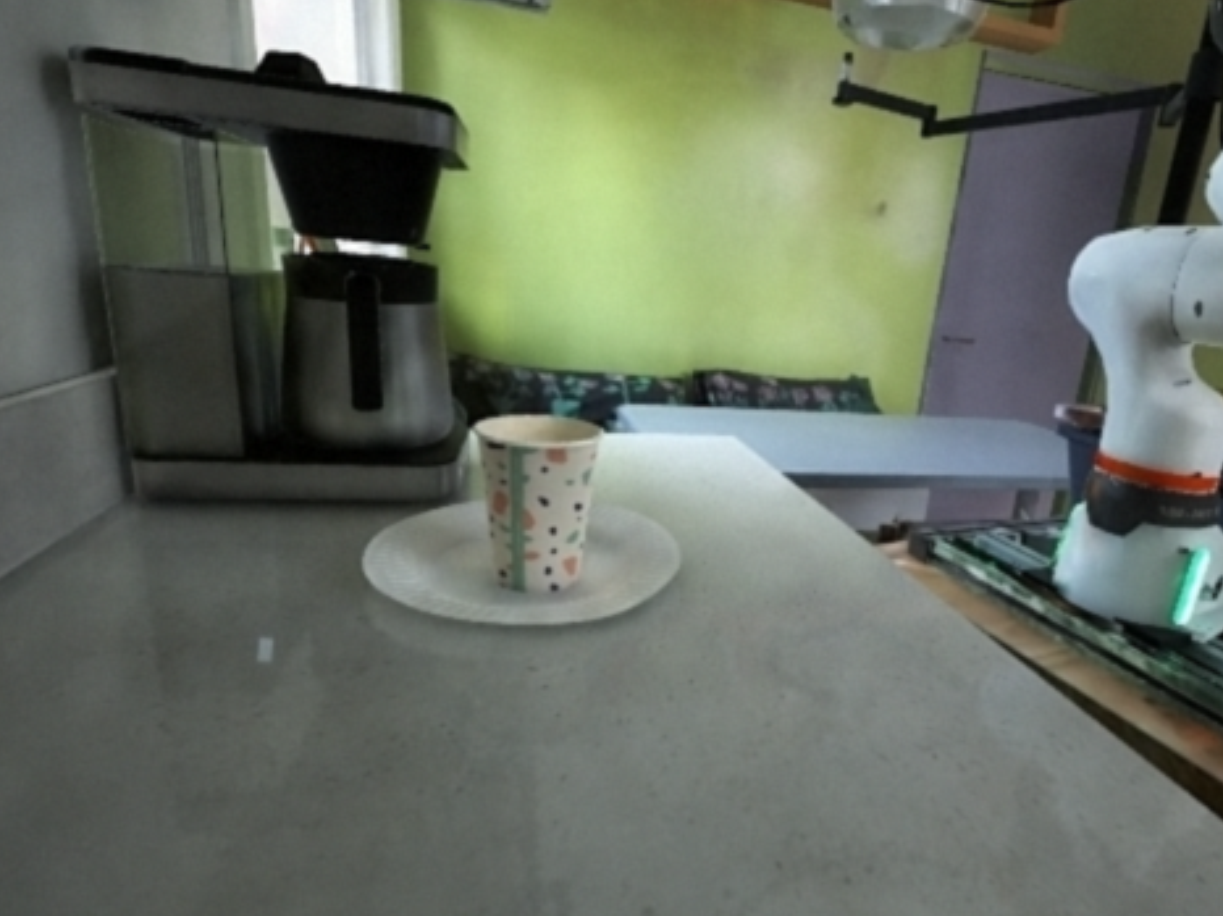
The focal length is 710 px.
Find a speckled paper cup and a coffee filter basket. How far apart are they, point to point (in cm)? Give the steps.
Speckled paper cup: at (526, 489), depth ≈ 46.4 cm
Coffee filter basket: at (366, 185), depth ≈ 59.3 cm
Difference across the image ≈ 30.2 cm
Depth difference = 59.3 − 46.4 = 12.9 cm
Straight-line distance = √(difference across the image² + depth difference²) = √(30.2² + 12.9²) = 32.8 cm
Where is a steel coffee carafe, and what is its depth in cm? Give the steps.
Pixel: (342, 353)
Opposite edges: (367, 254), (367, 451)
Apparent size = 451 − 254 = 197 px
True size ≈ 17.6 cm
Depth = focal length × true size ÷ apparent size = 710 × 17.6 ÷ 197 = 63.4 cm
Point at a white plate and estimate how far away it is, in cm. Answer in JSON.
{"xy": [413, 570], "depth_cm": 49.9}
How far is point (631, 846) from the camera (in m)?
0.29
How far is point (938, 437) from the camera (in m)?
2.11
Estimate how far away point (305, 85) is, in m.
0.54
